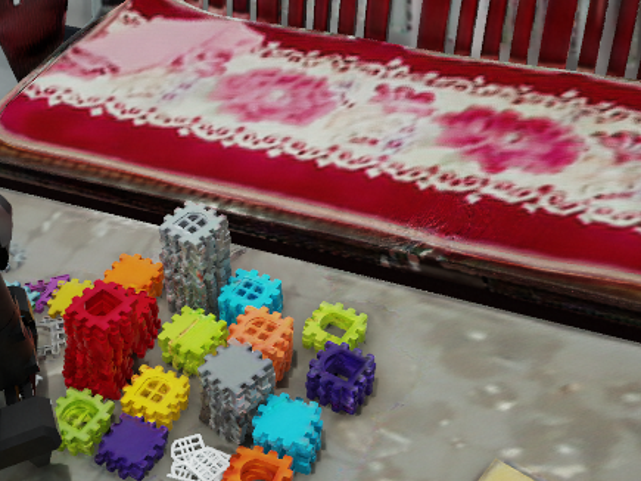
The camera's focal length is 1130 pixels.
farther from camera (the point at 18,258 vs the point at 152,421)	the point at 18,258
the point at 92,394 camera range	1.077 m
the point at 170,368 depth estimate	1.104 m
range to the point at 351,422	1.054 m
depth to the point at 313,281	1.194 m
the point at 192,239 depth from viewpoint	1.072 m
